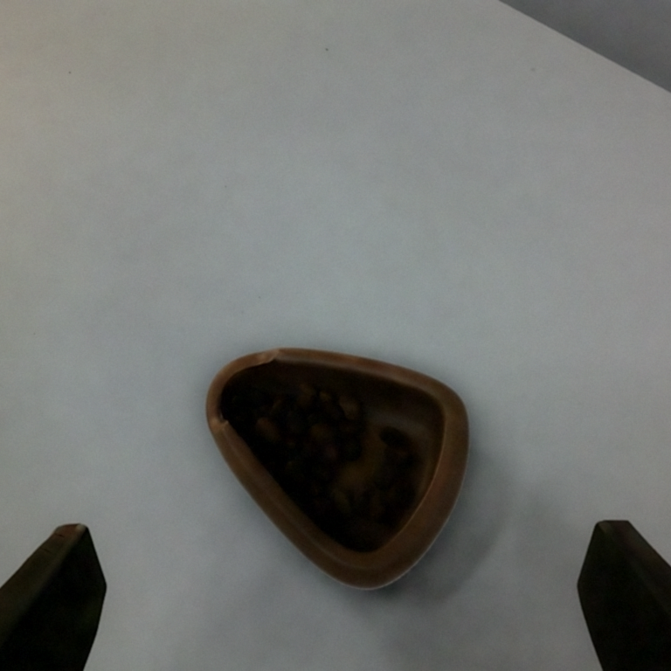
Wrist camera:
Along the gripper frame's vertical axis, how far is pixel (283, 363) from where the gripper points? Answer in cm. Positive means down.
1.4
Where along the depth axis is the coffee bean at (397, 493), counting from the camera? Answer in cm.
19.6
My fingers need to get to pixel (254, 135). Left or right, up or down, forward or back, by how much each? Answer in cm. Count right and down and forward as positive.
(-4.4, -4.1, 23.1)
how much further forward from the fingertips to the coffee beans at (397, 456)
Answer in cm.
7.7
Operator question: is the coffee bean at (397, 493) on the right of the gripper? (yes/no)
yes
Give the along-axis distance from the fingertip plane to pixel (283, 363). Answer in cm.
9.4
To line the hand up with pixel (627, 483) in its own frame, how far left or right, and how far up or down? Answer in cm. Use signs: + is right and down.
(10.8, 5.6)
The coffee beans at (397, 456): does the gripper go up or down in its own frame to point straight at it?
down
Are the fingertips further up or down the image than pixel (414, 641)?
up
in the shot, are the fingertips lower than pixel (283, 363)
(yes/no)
yes
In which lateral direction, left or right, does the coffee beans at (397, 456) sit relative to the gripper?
right
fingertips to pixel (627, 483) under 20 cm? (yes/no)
yes
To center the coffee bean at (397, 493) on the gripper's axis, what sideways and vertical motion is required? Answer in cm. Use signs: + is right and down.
(2.1, 5.0)
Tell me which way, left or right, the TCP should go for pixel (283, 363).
left
